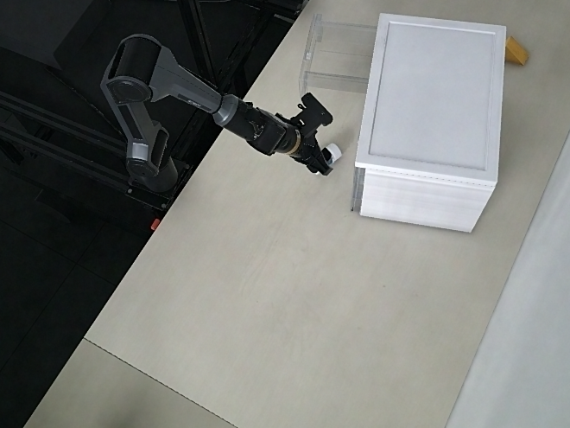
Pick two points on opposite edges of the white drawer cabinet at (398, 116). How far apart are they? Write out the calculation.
Real size ≈ 41.3 cm
Edges: (388, 219), (409, 15)
Size in pixels = √((409 − 388)² + (219 − 15)²) = 205 px
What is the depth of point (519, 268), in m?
1.165
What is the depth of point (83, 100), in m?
1.549
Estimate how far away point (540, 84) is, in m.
1.461
